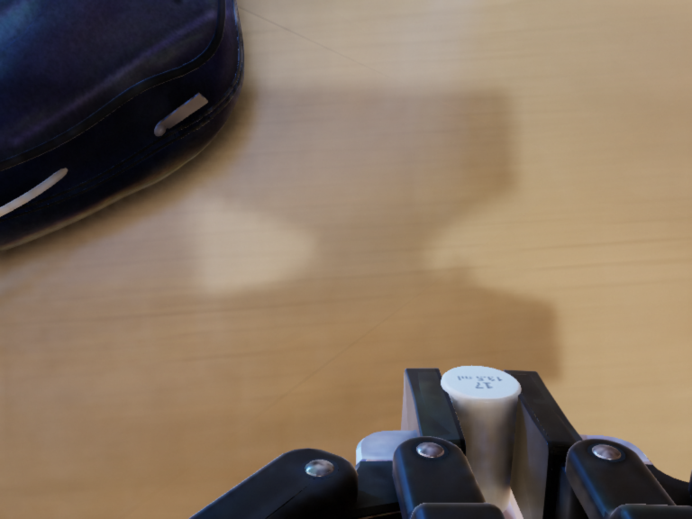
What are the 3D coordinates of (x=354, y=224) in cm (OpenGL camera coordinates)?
(0.4, 1.5, -32.2)

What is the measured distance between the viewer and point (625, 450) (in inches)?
4.91

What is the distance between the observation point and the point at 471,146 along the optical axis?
1.098 feet

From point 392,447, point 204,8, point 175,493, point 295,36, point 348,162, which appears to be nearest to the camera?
point 392,447

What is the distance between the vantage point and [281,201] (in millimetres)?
326

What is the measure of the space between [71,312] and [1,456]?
0.061m

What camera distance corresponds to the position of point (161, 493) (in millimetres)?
286

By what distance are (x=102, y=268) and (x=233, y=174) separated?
6.9 cm

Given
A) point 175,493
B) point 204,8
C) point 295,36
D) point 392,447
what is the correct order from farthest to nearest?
1. point 295,36
2. point 204,8
3. point 175,493
4. point 392,447

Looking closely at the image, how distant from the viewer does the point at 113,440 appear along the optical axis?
0.292m

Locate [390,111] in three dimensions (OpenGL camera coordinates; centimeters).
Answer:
(2.0, 6.7, -34.0)

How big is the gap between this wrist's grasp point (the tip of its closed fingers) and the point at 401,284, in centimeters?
14.6

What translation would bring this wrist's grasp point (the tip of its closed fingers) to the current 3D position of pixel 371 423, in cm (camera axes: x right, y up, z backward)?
(-1.7, -3.0, -12.5)

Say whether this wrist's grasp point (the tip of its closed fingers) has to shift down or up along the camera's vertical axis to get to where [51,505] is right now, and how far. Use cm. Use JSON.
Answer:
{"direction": "down", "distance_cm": 5.9}

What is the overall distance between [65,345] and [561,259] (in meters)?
0.209

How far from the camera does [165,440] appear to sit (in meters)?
0.292

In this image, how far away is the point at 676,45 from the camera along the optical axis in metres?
0.352

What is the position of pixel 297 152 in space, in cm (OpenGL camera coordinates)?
(-2.1, 4.8, -33.3)

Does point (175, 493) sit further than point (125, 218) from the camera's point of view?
No

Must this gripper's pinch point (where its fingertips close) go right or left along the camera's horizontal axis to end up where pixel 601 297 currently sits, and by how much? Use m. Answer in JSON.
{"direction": "right", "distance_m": 0.079}

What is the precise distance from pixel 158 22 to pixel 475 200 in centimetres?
15.1

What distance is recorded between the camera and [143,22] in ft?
0.978

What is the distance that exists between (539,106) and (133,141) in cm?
18.0

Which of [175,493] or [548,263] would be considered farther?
[548,263]

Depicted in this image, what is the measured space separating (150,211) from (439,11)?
16.5cm

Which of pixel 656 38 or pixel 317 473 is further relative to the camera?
pixel 656 38

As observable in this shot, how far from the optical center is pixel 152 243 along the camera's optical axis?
31.9cm
